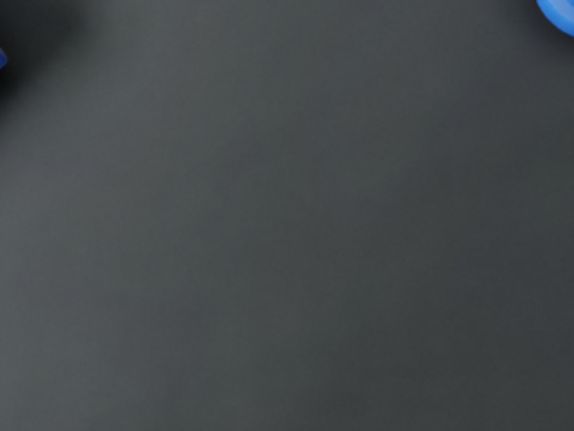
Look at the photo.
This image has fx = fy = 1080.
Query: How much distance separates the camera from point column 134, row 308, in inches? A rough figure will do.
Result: 5 inches from the camera.
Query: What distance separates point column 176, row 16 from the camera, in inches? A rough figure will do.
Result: Roughly 5 inches from the viewpoint.
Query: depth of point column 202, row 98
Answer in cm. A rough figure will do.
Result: I'd say 12 centimetres.
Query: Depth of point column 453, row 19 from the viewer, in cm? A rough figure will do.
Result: Maybe 12 centimetres.
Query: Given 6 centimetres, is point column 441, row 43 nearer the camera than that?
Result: Nope
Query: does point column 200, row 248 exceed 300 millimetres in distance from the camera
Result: Nope
